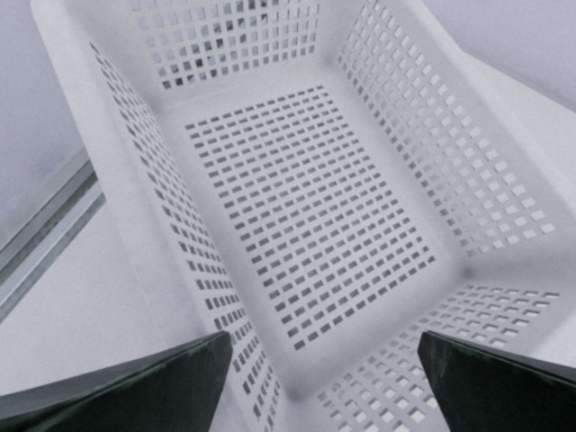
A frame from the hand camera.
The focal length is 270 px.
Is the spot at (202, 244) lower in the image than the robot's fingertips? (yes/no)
No
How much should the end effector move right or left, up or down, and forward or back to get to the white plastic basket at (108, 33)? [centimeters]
Left by 15.1cm, then up by 10.5cm, then forward by 16.9cm
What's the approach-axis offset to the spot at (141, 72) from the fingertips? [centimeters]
Approx. 19.6cm
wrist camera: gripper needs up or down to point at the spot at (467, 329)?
Down
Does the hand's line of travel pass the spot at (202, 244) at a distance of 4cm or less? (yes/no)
No
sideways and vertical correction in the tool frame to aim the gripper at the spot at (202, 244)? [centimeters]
Left by 7.9cm, then down by 2.6cm
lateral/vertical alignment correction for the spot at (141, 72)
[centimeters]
Left by 14.9cm, then up by 8.0cm
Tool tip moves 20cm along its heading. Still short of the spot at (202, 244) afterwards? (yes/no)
No
